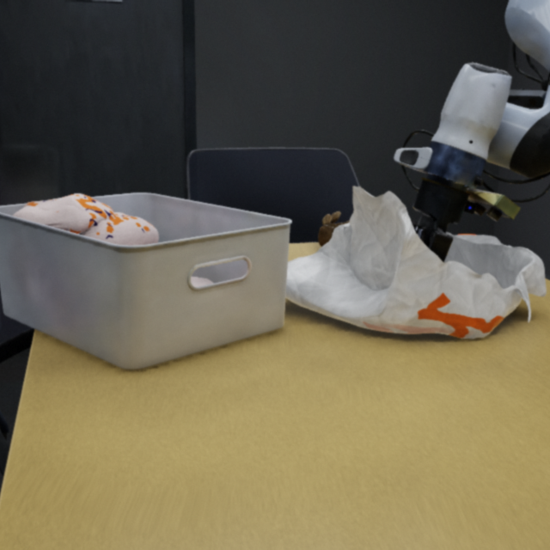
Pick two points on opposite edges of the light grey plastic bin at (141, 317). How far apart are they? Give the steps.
True size ~ 43.6 cm
Edge pixels: (1, 294), (287, 266)
Apparent size = sqrt((287 - 1)**2 + (294 - 266)**2) = 287 px
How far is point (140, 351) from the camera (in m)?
0.96
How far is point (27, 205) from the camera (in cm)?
117.9
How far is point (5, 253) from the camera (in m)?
1.14
